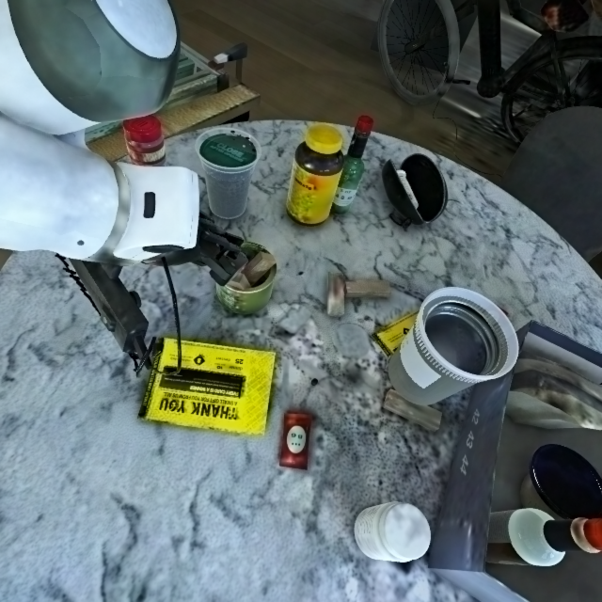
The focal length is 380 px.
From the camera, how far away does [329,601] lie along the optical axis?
0.391 meters

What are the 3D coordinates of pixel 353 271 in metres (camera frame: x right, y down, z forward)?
(0.089, -0.050, 0.640)

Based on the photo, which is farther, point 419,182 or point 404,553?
point 419,182

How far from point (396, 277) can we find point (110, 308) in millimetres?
455

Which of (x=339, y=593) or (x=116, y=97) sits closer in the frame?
(x=116, y=97)

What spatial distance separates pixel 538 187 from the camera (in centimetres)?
124.9

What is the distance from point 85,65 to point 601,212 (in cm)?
142.3

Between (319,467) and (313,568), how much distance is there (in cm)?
10.1

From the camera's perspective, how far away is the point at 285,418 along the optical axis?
0.481 meters

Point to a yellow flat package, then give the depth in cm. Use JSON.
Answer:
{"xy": [185, 400], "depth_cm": 46.8}

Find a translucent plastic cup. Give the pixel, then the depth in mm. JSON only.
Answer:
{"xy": [223, 182], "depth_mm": 575}

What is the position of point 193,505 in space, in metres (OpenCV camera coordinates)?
(-0.119, 0.227, 0.417)

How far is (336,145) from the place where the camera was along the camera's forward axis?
55.7cm

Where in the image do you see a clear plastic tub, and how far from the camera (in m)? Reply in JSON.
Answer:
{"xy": [418, 380], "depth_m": 0.457}

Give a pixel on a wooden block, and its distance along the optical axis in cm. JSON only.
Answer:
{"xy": [336, 294], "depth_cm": 58.8}

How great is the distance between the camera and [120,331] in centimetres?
35.2

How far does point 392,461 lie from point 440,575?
123 mm

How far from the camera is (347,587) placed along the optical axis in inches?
15.76

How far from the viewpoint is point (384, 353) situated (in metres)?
0.563

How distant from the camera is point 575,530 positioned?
31.8cm

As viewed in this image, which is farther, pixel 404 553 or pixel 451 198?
pixel 451 198
